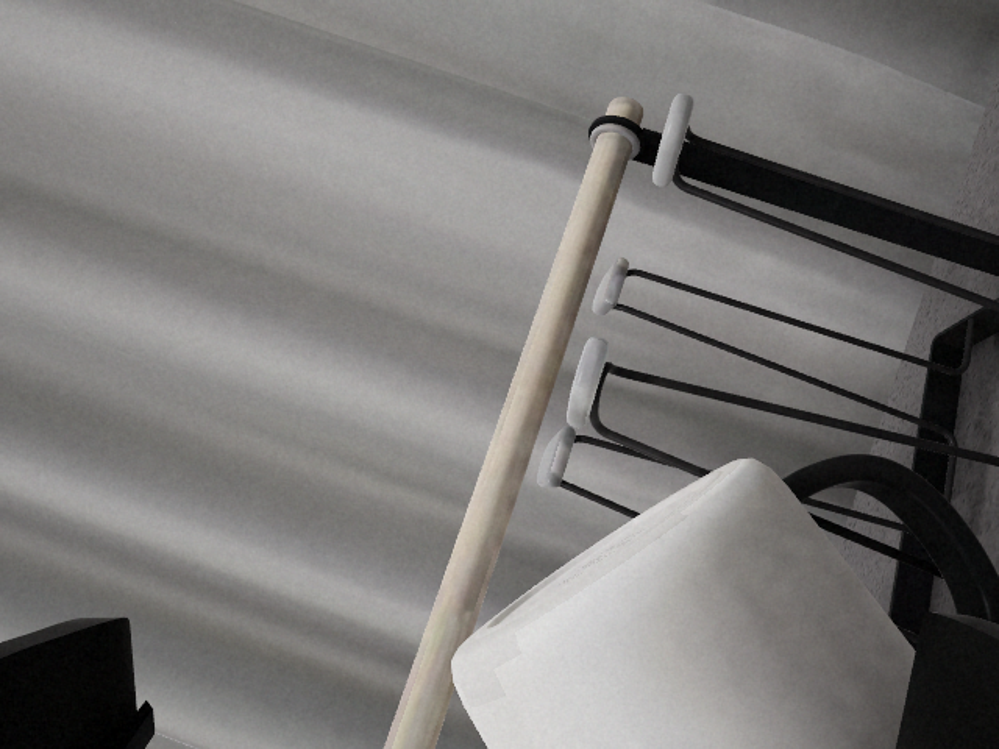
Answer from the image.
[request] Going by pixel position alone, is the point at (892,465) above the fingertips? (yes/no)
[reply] Yes.
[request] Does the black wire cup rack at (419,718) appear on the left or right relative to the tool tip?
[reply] left
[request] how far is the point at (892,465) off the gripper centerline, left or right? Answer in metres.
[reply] 0.093 metres right or so.
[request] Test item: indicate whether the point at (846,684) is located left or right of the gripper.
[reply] Right, judging by the image.
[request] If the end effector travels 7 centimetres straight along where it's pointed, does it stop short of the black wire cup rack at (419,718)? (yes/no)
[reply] Yes
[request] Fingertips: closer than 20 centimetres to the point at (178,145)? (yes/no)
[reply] No
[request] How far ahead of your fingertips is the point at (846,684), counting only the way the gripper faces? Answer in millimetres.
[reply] The point at (846,684): 26 millimetres.
